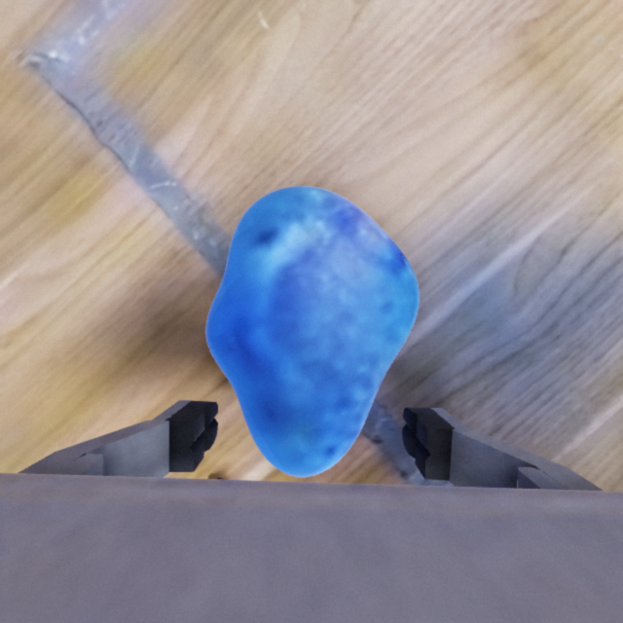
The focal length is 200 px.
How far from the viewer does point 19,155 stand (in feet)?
0.359

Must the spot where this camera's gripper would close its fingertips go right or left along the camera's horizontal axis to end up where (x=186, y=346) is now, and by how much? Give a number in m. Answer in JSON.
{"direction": "left", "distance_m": 0.070}

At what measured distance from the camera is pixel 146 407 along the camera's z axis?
115 mm

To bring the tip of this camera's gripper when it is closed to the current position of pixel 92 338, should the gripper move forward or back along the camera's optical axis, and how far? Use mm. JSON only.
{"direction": "forward", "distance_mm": 26}

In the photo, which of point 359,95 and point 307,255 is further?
point 359,95

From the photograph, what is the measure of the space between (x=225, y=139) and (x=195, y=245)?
2.35 inches

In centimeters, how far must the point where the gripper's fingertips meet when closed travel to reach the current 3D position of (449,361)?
8.5

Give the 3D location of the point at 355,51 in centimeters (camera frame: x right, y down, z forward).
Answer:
(2.4, -14.0, 10.8)

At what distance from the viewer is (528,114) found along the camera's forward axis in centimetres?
11.0

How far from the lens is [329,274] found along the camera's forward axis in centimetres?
7.9

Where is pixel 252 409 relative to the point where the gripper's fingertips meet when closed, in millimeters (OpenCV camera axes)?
(-22, -9, -9)

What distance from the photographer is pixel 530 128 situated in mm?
110

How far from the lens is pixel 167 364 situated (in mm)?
114

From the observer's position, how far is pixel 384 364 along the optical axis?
3.18 inches

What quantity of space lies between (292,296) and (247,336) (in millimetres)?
23

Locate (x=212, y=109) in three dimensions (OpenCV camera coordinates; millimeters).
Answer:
(-53, -109, 109)

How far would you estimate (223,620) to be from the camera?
0.065 ft

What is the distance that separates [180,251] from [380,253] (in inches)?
4.14

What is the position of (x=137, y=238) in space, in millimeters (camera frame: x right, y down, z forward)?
(-96, -40, 111)

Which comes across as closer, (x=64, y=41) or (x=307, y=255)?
(x=307, y=255)

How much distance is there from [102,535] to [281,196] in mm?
98

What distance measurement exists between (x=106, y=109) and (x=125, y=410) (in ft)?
0.543

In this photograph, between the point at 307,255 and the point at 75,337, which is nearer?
the point at 307,255

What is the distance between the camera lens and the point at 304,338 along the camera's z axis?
7.7cm

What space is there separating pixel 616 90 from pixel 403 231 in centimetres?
13.8
